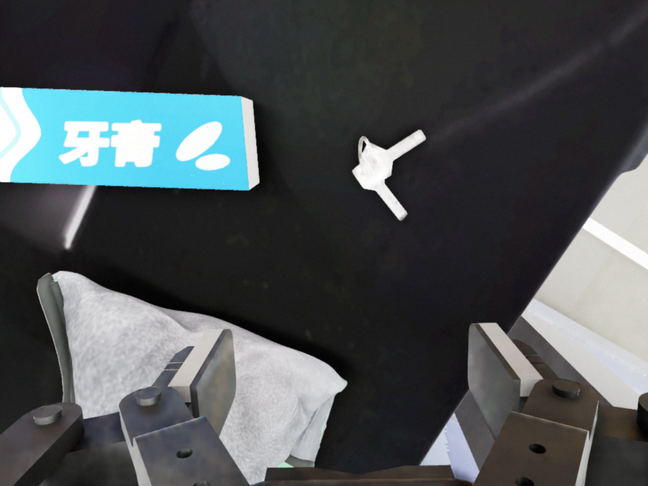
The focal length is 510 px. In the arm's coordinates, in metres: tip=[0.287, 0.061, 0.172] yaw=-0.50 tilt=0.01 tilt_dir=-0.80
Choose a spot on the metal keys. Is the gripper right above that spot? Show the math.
Metal keys: pixel (374, 166)
Going straight down, the gripper lands at: (341, 232)
Offset right in the picture: about 0.022 m
Offset up in the picture: about 0.043 m
Picture right, in the arm's axes = (cos(yaw), sin(yaw)) = (cos(-0.50), sin(-0.50)) = (0.878, -0.479)
Picture up, in the arm's axes = (-sin(yaw), cos(yaw)) = (0.479, 0.878)
Move = offset right * picture right + offset up * picture up = 0.022 * (0.878, -0.479) + 0.043 * (0.479, 0.878) = (0.040, 0.027) m
Target = tip + move = (0.287, 0.061) + (0.040, 0.027) = (0.327, 0.088) m
Length of the move = sqrt(0.040^2 + 0.027^2) = 0.048 m
Lined up (within 0.02 m)? 0.048 >= 0.02, so no
